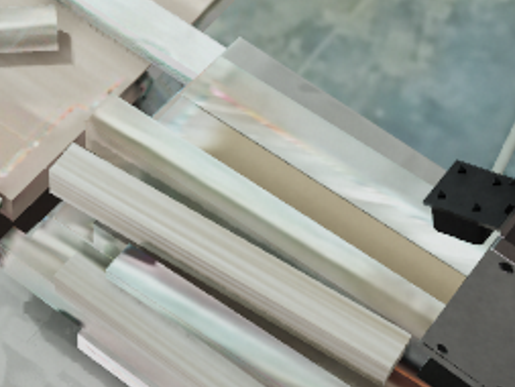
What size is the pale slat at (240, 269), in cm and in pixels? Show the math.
Physical size ≈ 20.0 cm
Opposite edges: (57, 162), (398, 361)
Size in pixels = √((398 − 57)² + (361 − 162)²) = 395 px
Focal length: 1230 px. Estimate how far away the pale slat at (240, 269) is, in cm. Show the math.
Distance = focal length × physical size ÷ size in pixels = 1230 × 20.0 ÷ 395 = 62.3 cm
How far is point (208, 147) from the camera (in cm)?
66.1
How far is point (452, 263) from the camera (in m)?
0.624
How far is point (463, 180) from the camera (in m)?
0.510
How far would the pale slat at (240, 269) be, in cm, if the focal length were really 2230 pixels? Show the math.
Distance = focal length × physical size ÷ size in pixels = 2230 × 20.0 ÷ 395 = 112.9 cm
